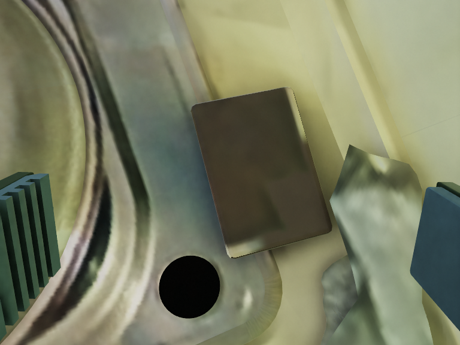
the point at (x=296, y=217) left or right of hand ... Right
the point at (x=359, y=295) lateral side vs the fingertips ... Right
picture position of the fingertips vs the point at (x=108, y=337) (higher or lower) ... Higher
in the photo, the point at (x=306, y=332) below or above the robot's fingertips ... Below
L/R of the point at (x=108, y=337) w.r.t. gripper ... Left
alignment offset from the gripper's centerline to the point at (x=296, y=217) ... 0.039 m right; 0.053 m down
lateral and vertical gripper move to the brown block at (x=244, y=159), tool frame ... 0.008 m right; 0.019 m down
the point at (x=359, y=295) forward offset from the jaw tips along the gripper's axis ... 0.102 m
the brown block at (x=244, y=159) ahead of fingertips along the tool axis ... 0.133 m
